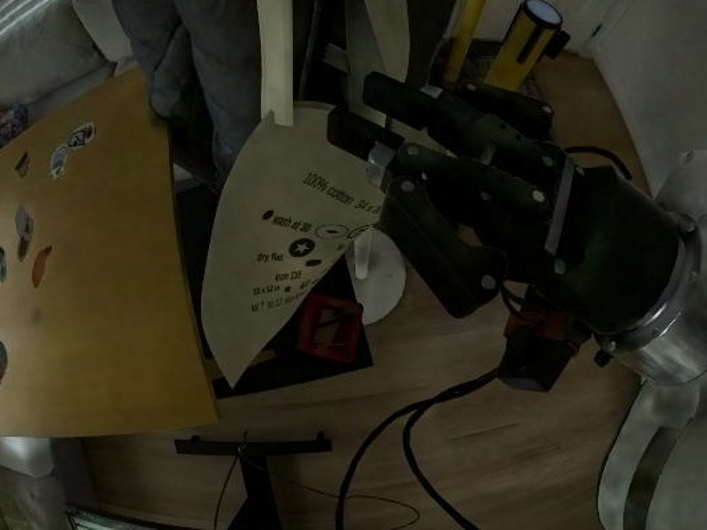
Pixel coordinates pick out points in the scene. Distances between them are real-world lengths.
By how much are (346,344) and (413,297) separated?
0.50 metres

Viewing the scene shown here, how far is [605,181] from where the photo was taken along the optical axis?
0.389 ft

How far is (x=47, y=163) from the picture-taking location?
1.178 ft

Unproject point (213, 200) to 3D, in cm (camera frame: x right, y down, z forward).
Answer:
(-39.5, -18.0, 90.0)

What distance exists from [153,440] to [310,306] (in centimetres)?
105.2

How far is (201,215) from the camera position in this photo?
2.928ft

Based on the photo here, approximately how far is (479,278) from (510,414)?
4.472 ft

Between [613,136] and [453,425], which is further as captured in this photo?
[613,136]

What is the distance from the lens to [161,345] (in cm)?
32.2

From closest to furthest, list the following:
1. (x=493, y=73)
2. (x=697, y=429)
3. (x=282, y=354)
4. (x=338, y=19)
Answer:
(x=697, y=429), (x=338, y=19), (x=493, y=73), (x=282, y=354)

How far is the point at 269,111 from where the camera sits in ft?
0.66

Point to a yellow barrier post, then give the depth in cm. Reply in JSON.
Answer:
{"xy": [526, 27], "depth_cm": 38.6}

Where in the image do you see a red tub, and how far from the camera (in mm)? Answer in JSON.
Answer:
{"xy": [352, 328], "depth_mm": 844}

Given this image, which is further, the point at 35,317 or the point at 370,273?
the point at 370,273

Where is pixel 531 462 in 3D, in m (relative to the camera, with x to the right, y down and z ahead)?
(0.754, 0.849, 1.153)

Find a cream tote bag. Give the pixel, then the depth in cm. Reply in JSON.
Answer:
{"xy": [306, 200], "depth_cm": 31.1}

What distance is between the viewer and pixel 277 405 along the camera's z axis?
119.4 cm

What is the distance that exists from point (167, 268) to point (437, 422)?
116.5 cm

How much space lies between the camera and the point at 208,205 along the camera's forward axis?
897 mm

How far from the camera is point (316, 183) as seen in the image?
11.62 inches
